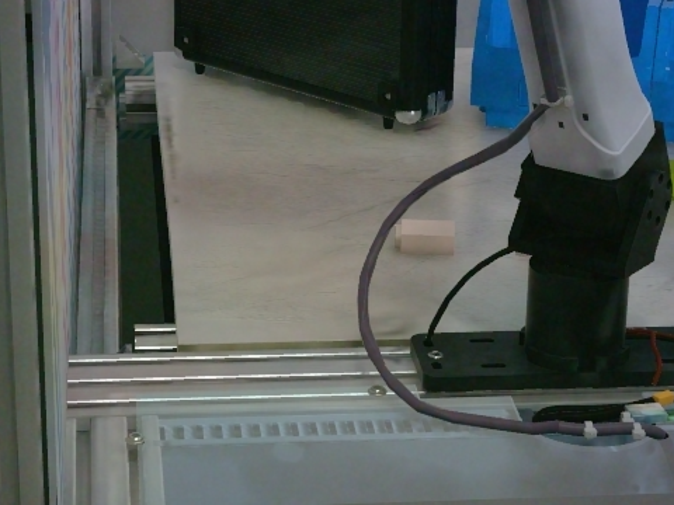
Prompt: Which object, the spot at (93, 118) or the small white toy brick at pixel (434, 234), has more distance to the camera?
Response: the spot at (93, 118)

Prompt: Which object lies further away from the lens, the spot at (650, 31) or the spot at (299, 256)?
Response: the spot at (650, 31)

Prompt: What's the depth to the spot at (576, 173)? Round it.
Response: 1.2 metres

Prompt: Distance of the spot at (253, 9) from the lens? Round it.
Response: 1.8 metres

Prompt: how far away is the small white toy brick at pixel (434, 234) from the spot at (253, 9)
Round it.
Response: 0.4 metres

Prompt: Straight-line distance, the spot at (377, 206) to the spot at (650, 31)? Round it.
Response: 0.3 metres

